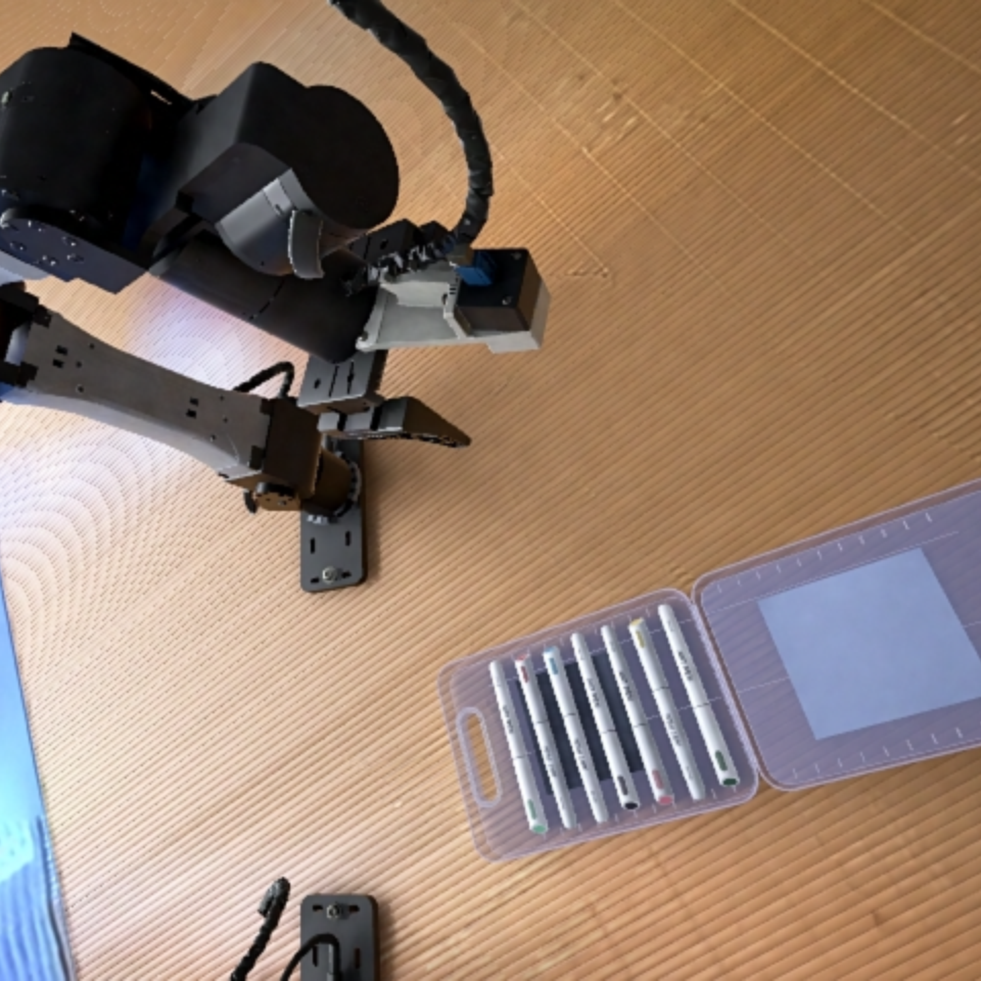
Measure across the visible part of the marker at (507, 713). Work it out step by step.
Actual size ≈ 7.8 cm
Endpoints: (492, 660), (520, 758)
Size in the image = √((520 − 492)² + (758 − 660)²) = 102 px
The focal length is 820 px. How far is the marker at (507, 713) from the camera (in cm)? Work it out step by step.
Distance = focal length × actual size ÷ size in the image = 820 × 7.8 ÷ 102 = 62.7 cm
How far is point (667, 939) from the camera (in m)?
0.561
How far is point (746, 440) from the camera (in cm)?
63.3
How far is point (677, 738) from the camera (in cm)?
58.1
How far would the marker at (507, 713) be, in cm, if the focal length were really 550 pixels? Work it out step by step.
Distance = focal length × actual size ÷ size in the image = 550 × 7.8 ÷ 102 = 42.1 cm
